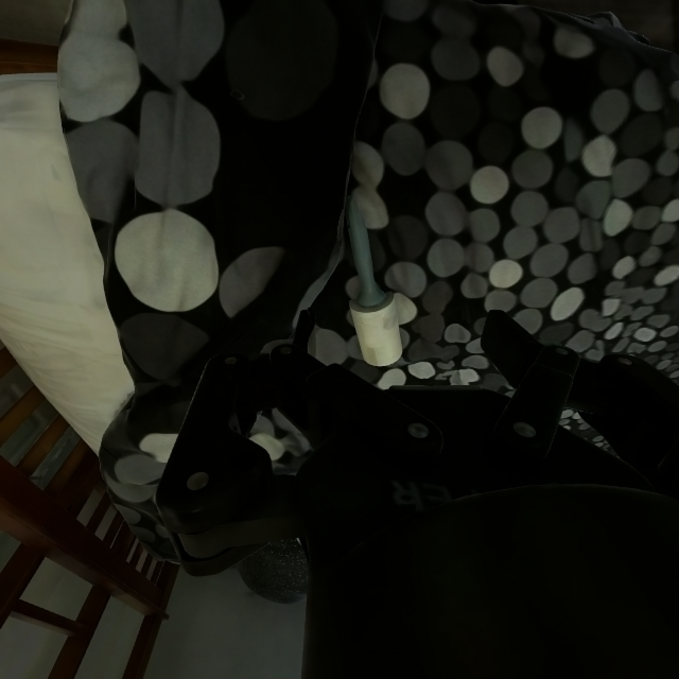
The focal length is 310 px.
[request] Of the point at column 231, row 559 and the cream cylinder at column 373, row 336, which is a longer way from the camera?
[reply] The cream cylinder at column 373, row 336 is more distant.
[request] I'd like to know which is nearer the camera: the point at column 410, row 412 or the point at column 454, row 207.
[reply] The point at column 410, row 412 is in front.
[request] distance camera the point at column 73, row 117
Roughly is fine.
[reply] I'd estimate 31 cm.
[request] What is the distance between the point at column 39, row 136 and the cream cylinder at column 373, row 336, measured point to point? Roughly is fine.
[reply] Roughly 44 cm.
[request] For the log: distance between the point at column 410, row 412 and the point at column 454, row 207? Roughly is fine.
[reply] 37 cm or so.
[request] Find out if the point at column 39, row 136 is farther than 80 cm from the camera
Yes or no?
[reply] No.
